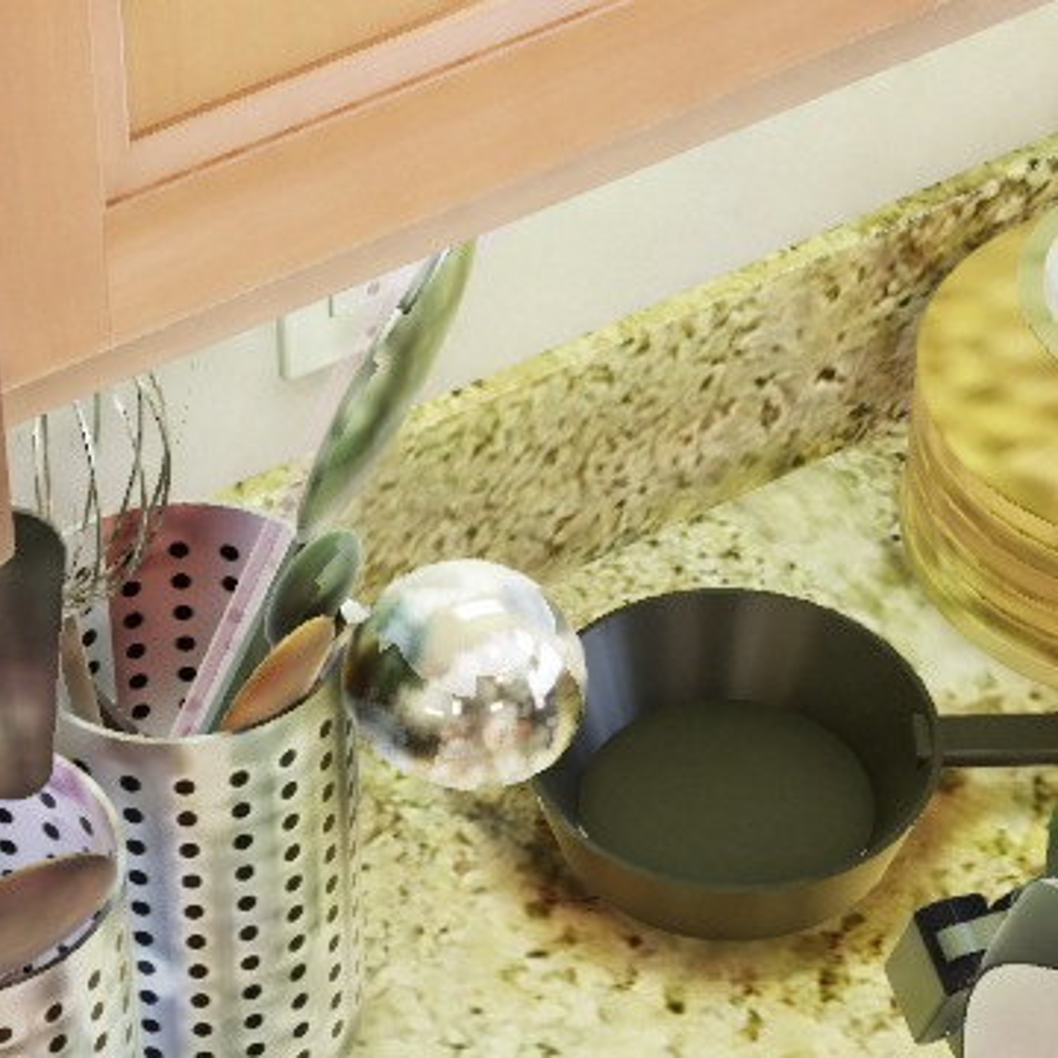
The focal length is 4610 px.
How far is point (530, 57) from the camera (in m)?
1.051
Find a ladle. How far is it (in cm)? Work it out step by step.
Pixel: (489, 703)
Opposite edges: (407, 573), (512, 784)
Apparent span = √((512 - 407)² + (784 - 573)²) = 236 px
True span ≈ 7.0 cm
Depth = focal length × true span / apparent span = 4610 × 7.0 / 236 = 136.7 cm
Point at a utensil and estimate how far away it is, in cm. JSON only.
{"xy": [339, 551], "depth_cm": 138.1}
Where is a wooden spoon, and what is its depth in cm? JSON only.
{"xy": [54, 906], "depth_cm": 131.4}
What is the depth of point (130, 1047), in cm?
140.6
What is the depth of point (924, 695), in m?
1.600
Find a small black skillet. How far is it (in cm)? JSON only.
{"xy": [724, 806], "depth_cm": 161.3}
